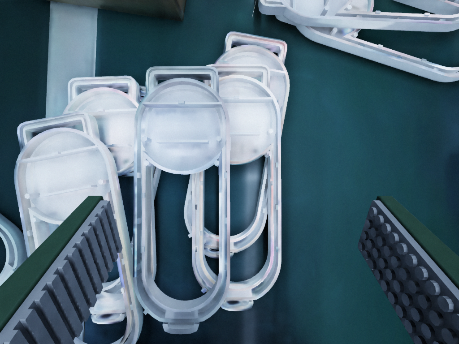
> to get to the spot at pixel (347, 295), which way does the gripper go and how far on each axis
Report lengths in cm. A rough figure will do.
Right by 9 centimetres, then down by 13 centimetres, then forward by 5 centimetres
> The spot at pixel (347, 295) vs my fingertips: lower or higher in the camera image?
Lower
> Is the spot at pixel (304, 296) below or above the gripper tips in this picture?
Below
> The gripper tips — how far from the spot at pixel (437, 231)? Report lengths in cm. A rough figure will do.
~20 centimetres
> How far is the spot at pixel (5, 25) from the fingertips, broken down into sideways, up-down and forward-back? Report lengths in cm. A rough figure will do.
Left by 20 centimetres, then up by 6 centimetres, then forward by 17 centimetres
